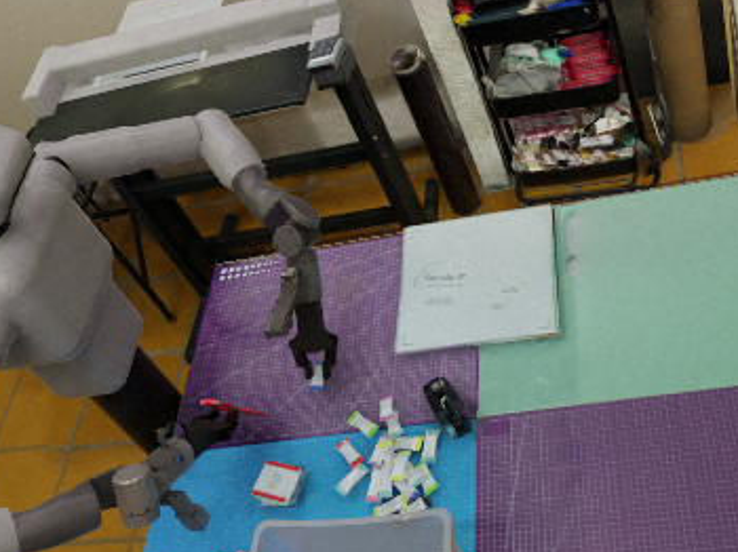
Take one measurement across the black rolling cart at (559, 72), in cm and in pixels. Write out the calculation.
Physical span: about 40.9 cm
Edges: (483, 89), (626, 58)
Span in pixels = sqrt((626 - 483)^2 + (89 - 58)^2) = 146 px
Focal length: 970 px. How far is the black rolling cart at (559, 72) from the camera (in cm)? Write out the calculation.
Depth = focal length * physical span / span in pixels = 970 * 40.9 / 146 = 271.7 cm
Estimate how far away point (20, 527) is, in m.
1.317
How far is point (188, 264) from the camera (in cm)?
306.9
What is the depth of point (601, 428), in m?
1.575
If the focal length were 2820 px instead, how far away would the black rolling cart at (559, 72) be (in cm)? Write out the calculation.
Depth = focal length * physical span / span in pixels = 2820 * 40.9 / 146 = 790.0 cm
